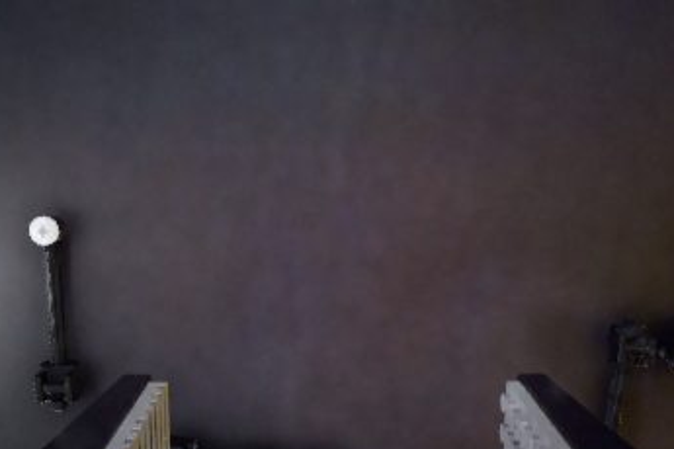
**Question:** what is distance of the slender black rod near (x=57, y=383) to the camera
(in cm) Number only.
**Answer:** 23.0

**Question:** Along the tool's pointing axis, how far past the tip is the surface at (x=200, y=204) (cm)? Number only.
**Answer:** 8.4

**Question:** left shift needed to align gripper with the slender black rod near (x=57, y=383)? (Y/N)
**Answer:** Y

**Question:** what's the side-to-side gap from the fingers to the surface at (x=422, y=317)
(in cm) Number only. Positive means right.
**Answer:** +2.5

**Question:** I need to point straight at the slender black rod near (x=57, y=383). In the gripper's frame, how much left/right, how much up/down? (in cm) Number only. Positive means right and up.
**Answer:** -6.9, -1.2

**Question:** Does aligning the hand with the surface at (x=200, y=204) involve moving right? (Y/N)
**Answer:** N

